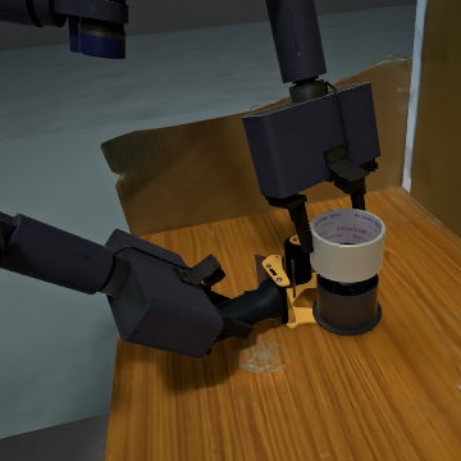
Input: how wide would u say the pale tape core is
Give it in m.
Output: 0.076
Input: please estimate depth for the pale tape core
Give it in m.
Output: 0.521
